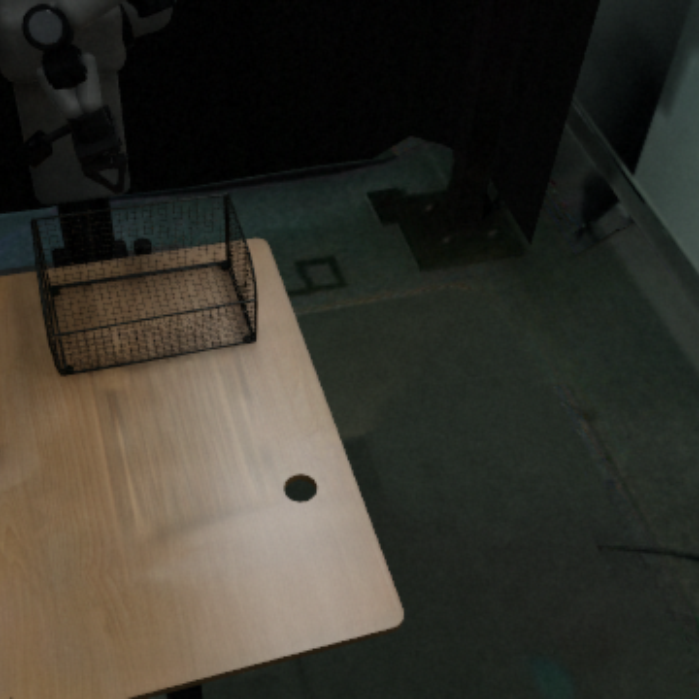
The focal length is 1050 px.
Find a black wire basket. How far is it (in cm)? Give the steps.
Position in the image: (247, 276)
Edges: (41, 298), (252, 263)
Size in the image = sqrt((252 - 41)**2 + (298 - 263)**2) = 214 px
Actual size ~ 36.9 cm
Depth = focal length * actual size / size in the image = 1050 * 36.9 / 214 = 181.1 cm
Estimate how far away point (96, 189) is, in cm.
192.9
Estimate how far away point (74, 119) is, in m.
1.544
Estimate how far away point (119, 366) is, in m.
1.692
